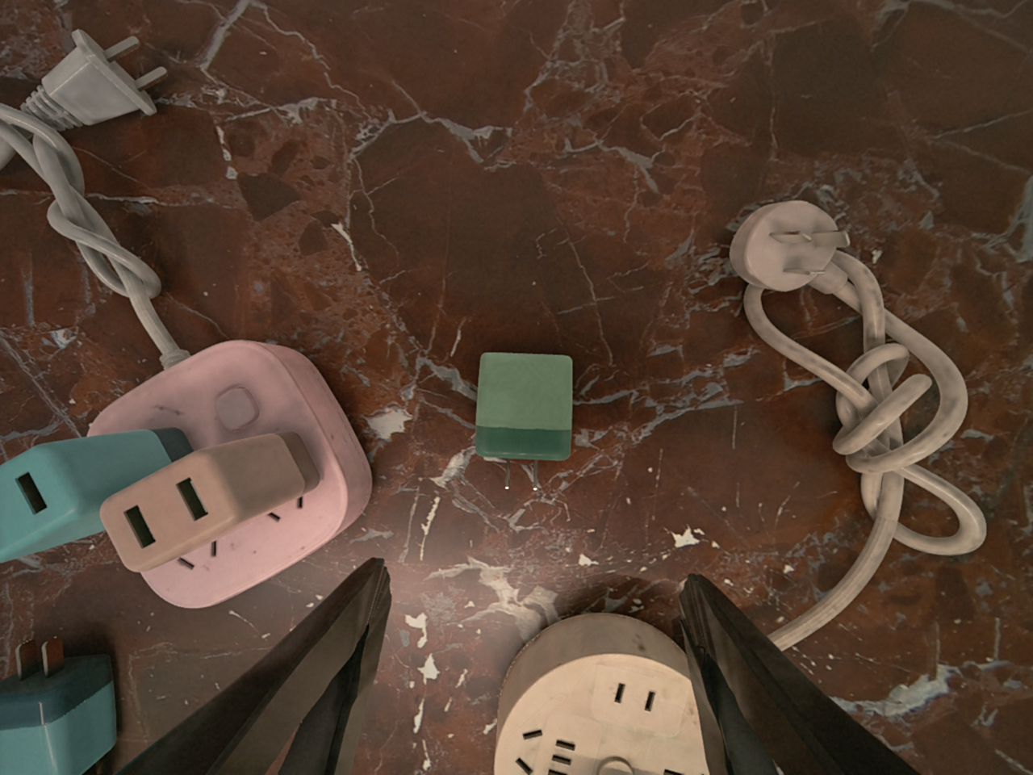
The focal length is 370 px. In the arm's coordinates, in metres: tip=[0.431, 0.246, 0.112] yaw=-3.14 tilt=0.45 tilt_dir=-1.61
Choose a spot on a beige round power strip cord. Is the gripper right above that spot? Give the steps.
Beige round power strip cord: pixel (882, 539)
Spot straight below the gripper: (528, 491)
Error right in the image ~ 0.155 m
Error up in the image ~ -0.013 m
Image right, in the arm's axes = (cos(yaw), sin(yaw)) = (cos(-3.14), sin(-3.14)) = (-1.000, -0.002)
Image up, in the arm's axes = (-sin(yaw), cos(yaw)) = (0.002, -1.000)
Move = error right * image right + error up * image up = 0.155 * (-1.000, -0.002) + (-0.013) * (0.002, -1.000) = (-0.155, 0.013) m
Target = tip + move = (0.431, 0.246) + (-0.155, 0.013) = (0.276, 0.259) m
Distance to move = sqrt((-0.155)**2 + 0.013**2) = 0.156 m
Lined up (within 0.02 m)? 0.156 >= 0.02, so no
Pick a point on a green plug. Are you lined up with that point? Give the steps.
Green plug: pixel (521, 404)
Spot straight below the gripper: (528, 491)
Error right in the image ~ -0.004 m
Error up in the image ~ 0.044 m
Image right, in the arm's axes = (cos(yaw), sin(yaw)) = (cos(-3.14), sin(-3.14)) = (-1.000, -0.002)
Image up, in the arm's axes = (-sin(yaw), cos(yaw)) = (0.002, -1.000)
Move = error right * image right + error up * image up = -0.004 * (-1.000, -0.002) + 0.044 * (0.002, -1.000) = (0.004, -0.044) m
Target = tip + move = (0.431, 0.246) + (0.004, -0.044) = (0.435, 0.202) m
Distance to move = sqrt(0.004**2 + (-0.044)**2) = 0.044 m
Lined up (within 0.02 m)? 0.044 >= 0.02, so no
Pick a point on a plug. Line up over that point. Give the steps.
Plug: pixel (169, 529)
Spot straight below the gripper: (528, 491)
Error right in the image ~ -0.107 m
Error up in the image ~ 0.007 m, after correcting for the viewing angle (in raw pixels, the point is below the landing spot)
Image right, in the arm's axes = (cos(yaw), sin(yaw)) = (cos(-3.14), sin(-3.14)) = (-1.000, -0.002)
Image up, in the arm's axes = (-sin(yaw), cos(yaw)) = (0.002, -1.000)
Move = error right * image right + error up * image up = -0.107 * (-1.000, -0.002) + 0.007 * (0.002, -1.000) = (0.107, -0.007) m
Target = tip + move = (0.431, 0.246) + (0.107, -0.007) = (0.538, 0.239) m
Distance to move = sqrt(0.107**2 + (-0.007)**2) = 0.107 m
Lined up already (within 0.02 m)? 0.107 >= 0.02, so no
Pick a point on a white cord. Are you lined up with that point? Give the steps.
White cord: pixel (152, 317)
Spot straight below the gripper: (528, 491)
Error right in the image ~ -0.172 m
Error up in the image ~ 0.080 m
Image right, in the arm's axes = (cos(yaw), sin(yaw)) = (cos(-3.14), sin(-3.14)) = (-1.000, -0.002)
Image up, in the arm's axes = (-sin(yaw), cos(yaw)) = (0.002, -1.000)
Move = error right * image right + error up * image up = -0.172 * (-1.000, -0.002) + 0.080 * (0.002, -1.000) = (0.172, -0.080) m
Target = tip + move = (0.431, 0.246) + (0.172, -0.080) = (0.603, 0.166) m
Distance to move = sqrt(0.172**2 + (-0.080)**2) = 0.190 m
Lined up (within 0.02 m)? 0.190 >= 0.02, so no
